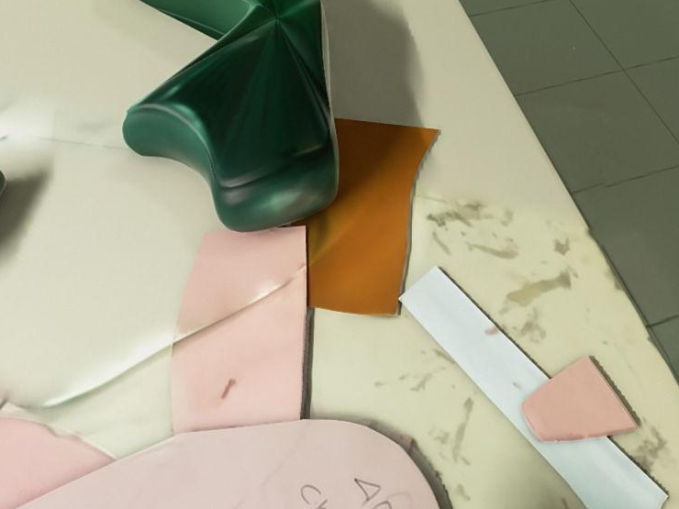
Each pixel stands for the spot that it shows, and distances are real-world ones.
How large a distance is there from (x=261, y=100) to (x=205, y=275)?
12.3 centimetres

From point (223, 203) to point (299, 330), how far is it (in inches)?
3.72

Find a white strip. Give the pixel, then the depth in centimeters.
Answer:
(491,364), 29.4 centimeters

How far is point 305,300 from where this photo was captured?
0.32 metres

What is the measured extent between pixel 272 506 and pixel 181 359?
103 mm

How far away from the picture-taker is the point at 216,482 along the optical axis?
26.7 cm

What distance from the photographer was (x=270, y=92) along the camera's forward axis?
33.6cm

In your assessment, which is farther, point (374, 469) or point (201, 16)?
point (201, 16)

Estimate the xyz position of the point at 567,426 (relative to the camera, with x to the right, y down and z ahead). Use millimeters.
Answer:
(132, 100, 272)

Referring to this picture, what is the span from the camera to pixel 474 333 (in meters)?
0.30

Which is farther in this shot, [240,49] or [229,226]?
[240,49]

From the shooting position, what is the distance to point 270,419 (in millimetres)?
284

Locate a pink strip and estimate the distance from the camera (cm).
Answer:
[233, 312], 31.9 cm

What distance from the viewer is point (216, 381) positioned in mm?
298

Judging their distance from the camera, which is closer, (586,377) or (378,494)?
(378,494)

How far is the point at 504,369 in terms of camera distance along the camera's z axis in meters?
0.29

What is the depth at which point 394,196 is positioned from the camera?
0.36 metres

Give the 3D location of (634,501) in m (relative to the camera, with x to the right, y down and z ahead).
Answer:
(0.161, 0.135, 0.253)

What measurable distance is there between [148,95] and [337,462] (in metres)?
0.27
